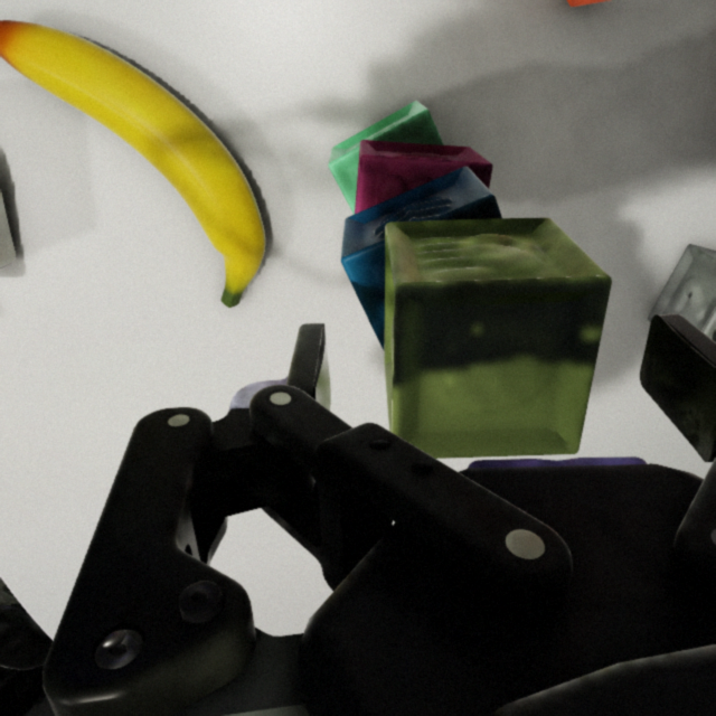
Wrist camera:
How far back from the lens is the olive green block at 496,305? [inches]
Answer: Looks like 5.9 inches.
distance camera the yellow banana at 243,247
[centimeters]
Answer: Approximately 33.0 centimeters.
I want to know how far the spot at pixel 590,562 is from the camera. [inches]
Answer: The spot at pixel 590,562 sits about 3.1 inches away.
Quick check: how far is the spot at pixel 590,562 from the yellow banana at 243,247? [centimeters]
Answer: It's about 28.2 centimeters.
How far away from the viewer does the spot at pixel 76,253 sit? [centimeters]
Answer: Looks like 36.3 centimeters.
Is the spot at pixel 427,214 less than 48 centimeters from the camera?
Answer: yes
